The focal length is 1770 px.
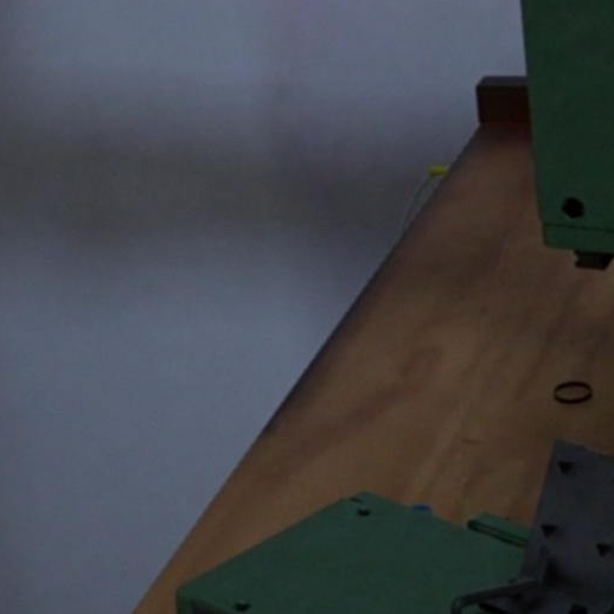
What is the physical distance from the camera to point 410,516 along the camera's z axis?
46.8 cm

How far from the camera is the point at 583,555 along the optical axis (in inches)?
16.70

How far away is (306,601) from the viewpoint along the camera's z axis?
42.9 cm

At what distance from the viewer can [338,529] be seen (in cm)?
46.3

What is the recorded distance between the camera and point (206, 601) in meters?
0.43

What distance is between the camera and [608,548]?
418 millimetres

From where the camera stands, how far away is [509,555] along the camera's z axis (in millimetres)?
447

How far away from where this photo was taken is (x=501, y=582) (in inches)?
17.10
